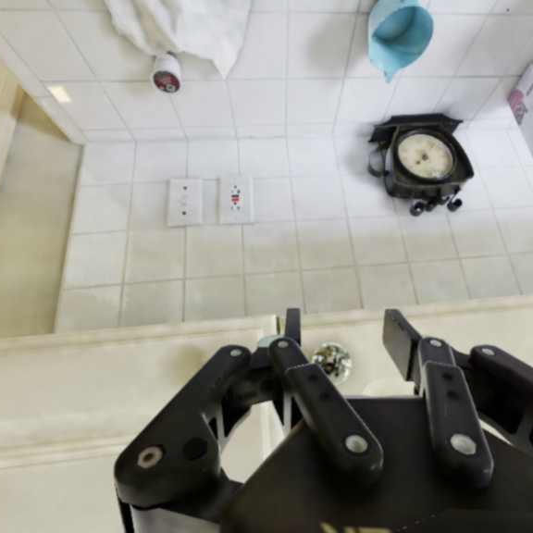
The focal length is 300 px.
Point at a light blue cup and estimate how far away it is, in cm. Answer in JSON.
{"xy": [400, 23], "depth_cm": 48.9}
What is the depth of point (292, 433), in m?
0.08
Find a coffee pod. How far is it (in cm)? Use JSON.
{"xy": [165, 81], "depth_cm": 50.0}
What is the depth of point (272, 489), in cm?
6.6
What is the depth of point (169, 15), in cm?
43.0
